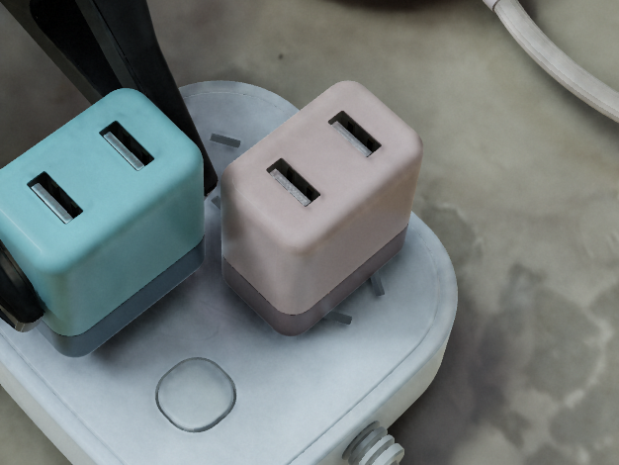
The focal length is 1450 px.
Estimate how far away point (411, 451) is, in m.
0.357
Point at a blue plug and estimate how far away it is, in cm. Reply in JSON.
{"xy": [141, 182], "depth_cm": 28.6}
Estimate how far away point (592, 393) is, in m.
0.369
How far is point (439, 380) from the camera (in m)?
0.367
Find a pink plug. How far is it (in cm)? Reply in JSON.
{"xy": [318, 225], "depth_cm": 29.8}
